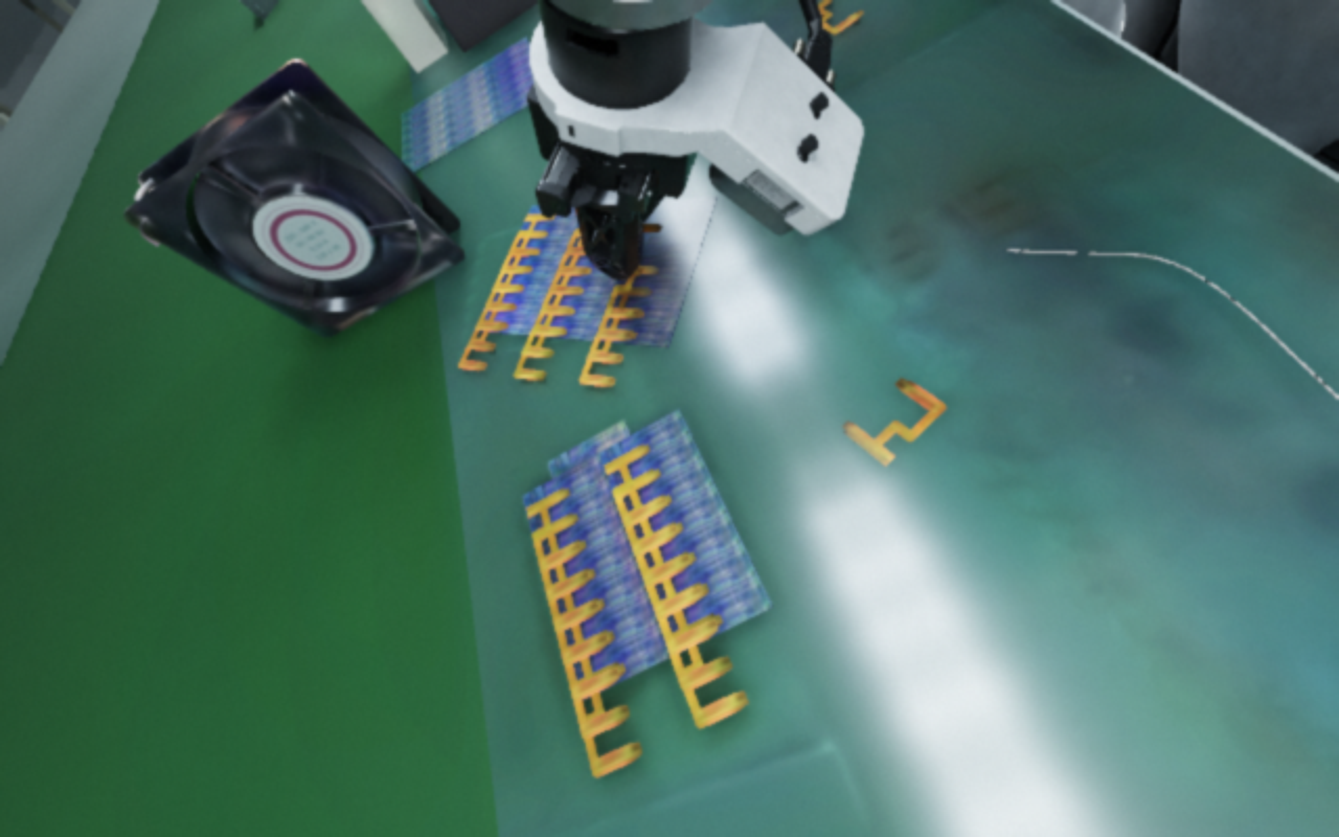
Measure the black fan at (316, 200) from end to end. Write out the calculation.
Actual size ≈ 13.0 cm
Edges: (232, 284), (380, 138)
Size in the image = √((380 - 232)² + (284 - 138)²) = 208 px
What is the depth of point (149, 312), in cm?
50.3
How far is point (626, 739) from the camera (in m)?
0.203
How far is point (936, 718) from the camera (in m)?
0.173
